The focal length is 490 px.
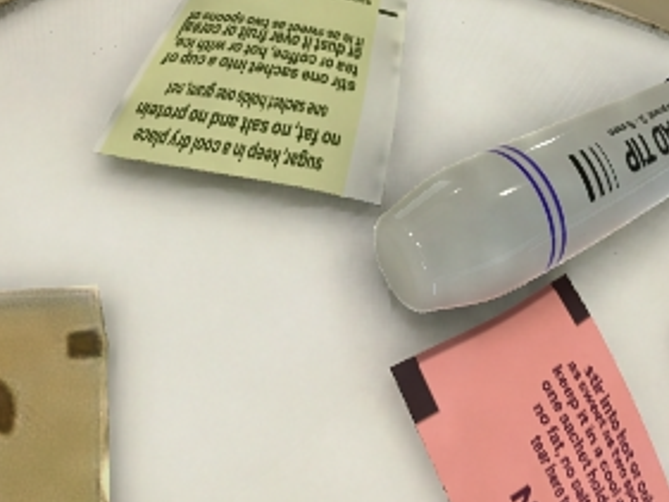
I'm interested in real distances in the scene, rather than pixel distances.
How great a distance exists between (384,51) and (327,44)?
0.036 ft

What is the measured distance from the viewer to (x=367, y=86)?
0.082 meters

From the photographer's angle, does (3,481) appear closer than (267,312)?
Yes

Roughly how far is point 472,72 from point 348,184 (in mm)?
43

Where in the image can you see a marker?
(463, 231)

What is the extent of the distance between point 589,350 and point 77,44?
106 mm

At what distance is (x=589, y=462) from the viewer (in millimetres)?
61

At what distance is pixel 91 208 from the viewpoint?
0.067 m

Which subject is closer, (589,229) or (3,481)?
(3,481)

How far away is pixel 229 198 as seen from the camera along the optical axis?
72 mm

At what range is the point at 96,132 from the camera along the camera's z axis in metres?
0.073

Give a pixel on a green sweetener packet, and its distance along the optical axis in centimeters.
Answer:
[279, 39], 8.3 centimeters

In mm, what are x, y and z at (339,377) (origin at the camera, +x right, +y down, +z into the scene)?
(1, 17, 64)

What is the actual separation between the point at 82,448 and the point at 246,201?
0.042 meters

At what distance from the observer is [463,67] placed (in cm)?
9.3

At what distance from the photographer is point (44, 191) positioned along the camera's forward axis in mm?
67

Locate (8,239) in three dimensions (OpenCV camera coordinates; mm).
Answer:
(-49, -2, 63)

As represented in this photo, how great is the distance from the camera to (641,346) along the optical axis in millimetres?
74
